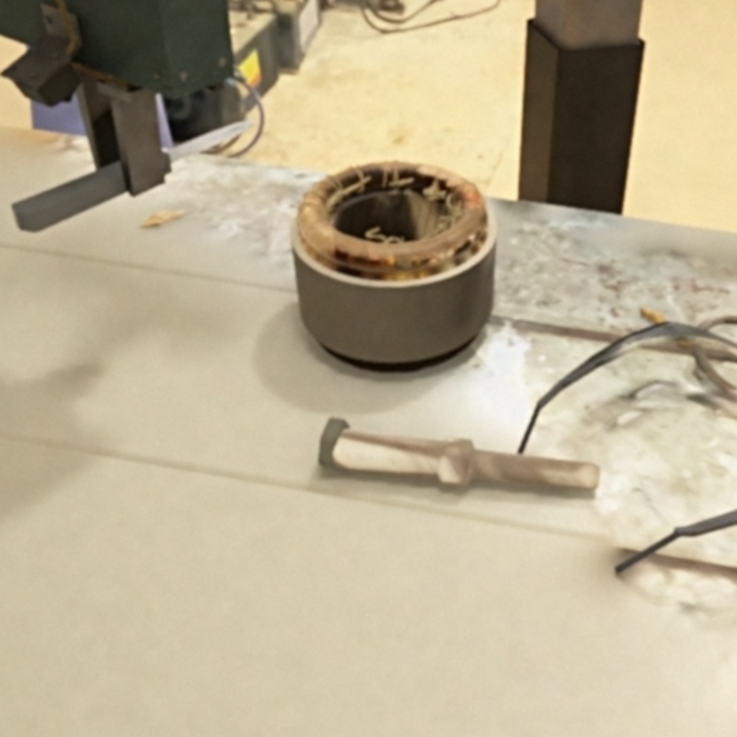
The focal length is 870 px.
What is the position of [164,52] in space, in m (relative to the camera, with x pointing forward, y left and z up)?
(0.458, 0.100, 0.162)

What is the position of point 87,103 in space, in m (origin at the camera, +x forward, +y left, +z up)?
(0.543, 0.159, 0.158)

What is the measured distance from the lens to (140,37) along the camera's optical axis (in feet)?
1.52

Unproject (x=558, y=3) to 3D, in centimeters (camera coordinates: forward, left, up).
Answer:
(110.6, -25.2, 49.7)

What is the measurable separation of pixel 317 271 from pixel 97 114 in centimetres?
15.7

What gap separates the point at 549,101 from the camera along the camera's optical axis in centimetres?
118.7

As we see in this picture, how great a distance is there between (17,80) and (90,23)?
47 millimetres

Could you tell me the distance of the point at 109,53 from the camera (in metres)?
0.49

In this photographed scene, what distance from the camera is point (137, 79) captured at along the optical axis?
484mm

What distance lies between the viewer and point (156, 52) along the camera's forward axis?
0.46m

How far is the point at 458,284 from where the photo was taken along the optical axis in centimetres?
57.3

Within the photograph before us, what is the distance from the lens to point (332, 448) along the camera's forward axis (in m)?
0.55

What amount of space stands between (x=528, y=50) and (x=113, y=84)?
86.2cm

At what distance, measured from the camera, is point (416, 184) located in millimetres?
639

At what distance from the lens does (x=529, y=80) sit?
4.073 ft
